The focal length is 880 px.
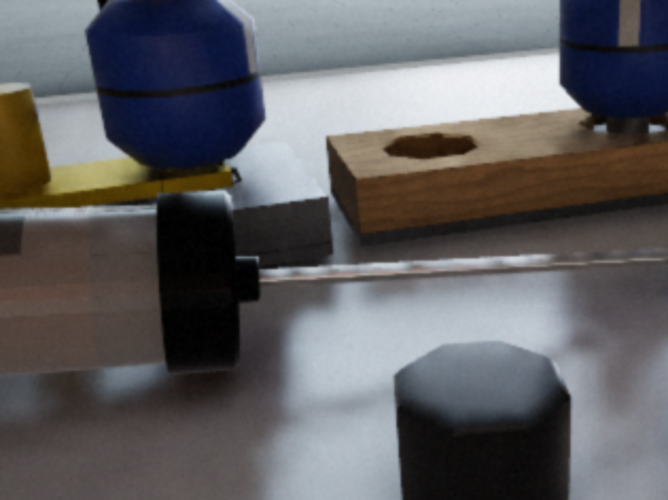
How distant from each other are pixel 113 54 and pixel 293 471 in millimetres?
133

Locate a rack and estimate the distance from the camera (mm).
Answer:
(376, 200), 258 mm

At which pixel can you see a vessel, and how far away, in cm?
(654,43), 26.1 cm

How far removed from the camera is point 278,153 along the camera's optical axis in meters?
0.298

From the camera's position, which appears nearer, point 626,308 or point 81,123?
point 626,308

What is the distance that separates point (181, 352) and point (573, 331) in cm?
8.9

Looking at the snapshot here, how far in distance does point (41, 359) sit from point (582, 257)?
0.122 m

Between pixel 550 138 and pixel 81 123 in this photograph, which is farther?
pixel 81 123

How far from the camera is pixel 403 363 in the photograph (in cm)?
19.4

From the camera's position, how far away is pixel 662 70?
26.4 cm

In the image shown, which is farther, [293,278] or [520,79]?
[520,79]

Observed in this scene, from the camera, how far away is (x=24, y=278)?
0.174 metres

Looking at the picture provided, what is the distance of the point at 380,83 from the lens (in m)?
0.505

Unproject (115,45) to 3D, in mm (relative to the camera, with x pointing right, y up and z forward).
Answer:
(-57, 54, 240)

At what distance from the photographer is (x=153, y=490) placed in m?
0.159

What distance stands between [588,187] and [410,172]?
5.8cm

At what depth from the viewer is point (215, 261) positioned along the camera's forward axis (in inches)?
6.95

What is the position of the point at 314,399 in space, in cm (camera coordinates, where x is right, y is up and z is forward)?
(-0.4, -3.1, 18.3)

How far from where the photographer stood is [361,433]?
0.170 meters
